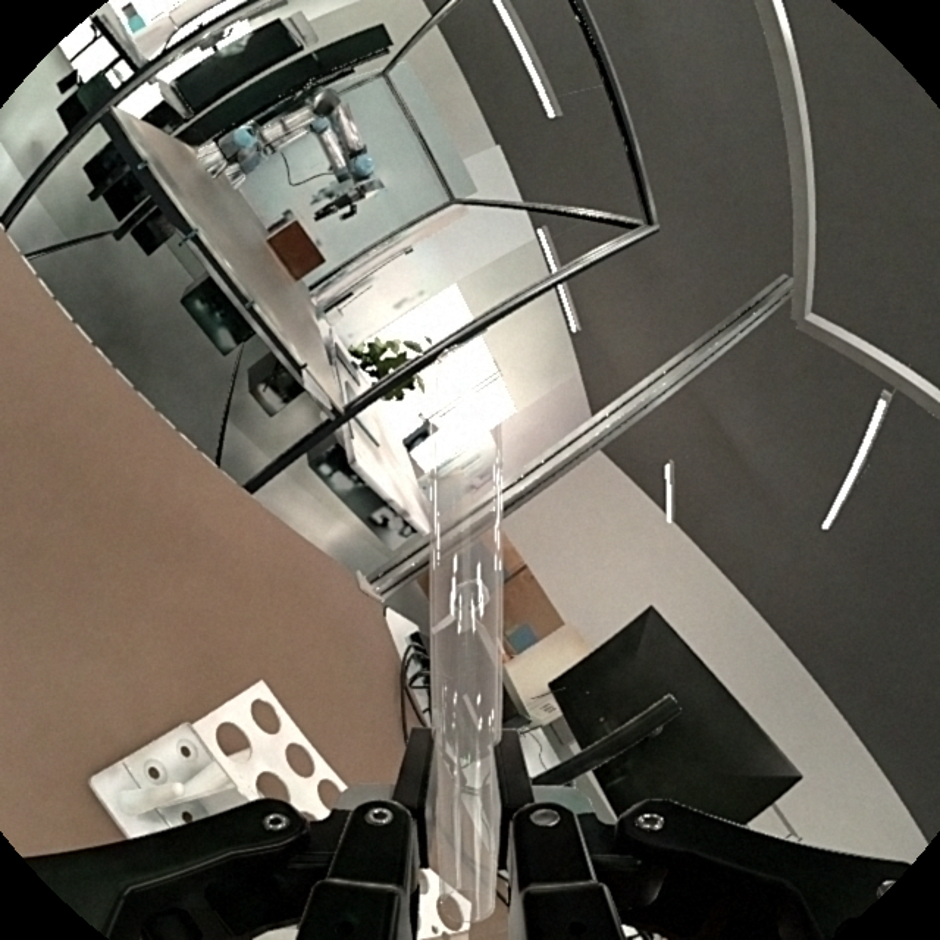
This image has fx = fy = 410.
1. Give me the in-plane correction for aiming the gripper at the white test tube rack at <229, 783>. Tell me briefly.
Roughly 0.116 m to the left and 0.067 m down.
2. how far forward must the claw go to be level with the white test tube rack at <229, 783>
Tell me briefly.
0.044 m.
